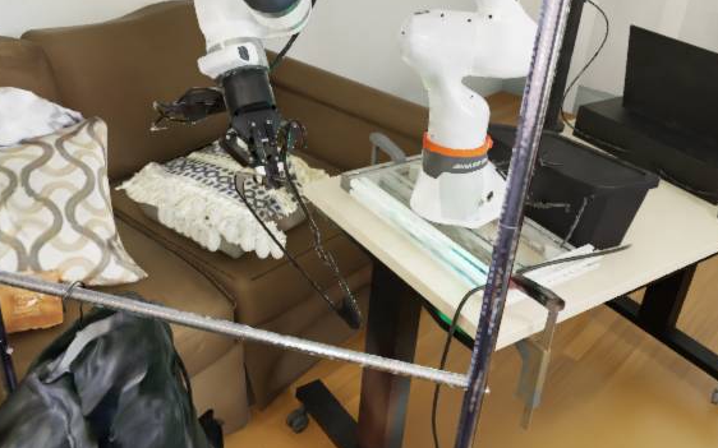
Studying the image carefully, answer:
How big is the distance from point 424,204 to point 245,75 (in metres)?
0.470

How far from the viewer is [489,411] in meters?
2.093

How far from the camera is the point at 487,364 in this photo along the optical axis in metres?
0.876

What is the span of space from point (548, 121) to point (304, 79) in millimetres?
843

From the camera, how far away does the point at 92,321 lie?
1.168 m

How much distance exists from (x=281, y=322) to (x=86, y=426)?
84.7 centimetres

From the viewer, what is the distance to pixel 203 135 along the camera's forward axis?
227.2 cm

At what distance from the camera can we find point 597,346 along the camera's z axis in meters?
2.393

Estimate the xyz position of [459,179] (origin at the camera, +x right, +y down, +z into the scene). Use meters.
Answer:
(0.188, -0.084, 1.375)

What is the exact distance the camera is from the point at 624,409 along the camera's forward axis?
214.0 centimetres

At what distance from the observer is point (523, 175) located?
2.442ft

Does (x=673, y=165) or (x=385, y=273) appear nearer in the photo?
(x=385, y=273)

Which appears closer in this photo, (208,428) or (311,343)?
(311,343)

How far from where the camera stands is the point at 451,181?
1379 millimetres

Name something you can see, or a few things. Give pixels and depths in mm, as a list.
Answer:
- clothes rack (520, 192): 754 mm
- black coat hanger (350, 309): 1012 mm

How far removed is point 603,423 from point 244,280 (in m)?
1.109

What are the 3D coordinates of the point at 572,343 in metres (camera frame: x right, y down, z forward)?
(0.701, 0.393, 2.396)

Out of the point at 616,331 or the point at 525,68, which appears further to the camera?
the point at 616,331
